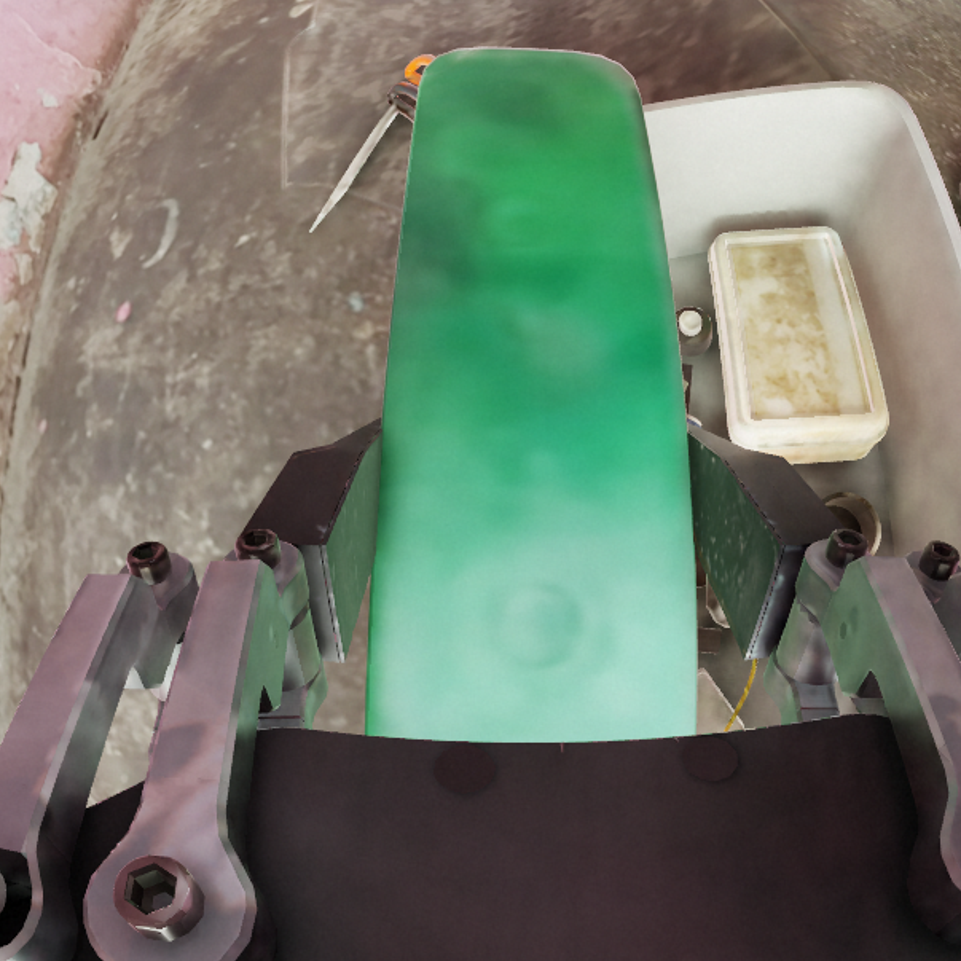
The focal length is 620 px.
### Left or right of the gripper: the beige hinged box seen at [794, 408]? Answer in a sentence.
To line up with the beige hinged box, the gripper must shift right.

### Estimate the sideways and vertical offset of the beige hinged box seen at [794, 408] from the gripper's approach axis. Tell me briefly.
You'd move 3.9 in right and 0.9 in down.

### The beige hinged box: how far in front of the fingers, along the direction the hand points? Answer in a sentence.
Counting only the direction the gripper points, the beige hinged box is ahead of the jaw tips by 2.6 in.

